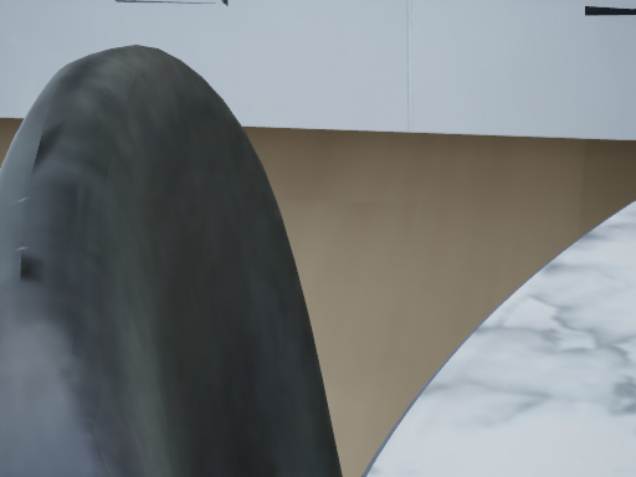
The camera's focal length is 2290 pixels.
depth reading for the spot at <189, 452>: 0.567 m
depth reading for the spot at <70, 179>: 0.544 m
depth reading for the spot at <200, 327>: 0.623 m
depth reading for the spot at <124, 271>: 0.534 m
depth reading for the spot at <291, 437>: 0.716 m
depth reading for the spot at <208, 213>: 0.655 m
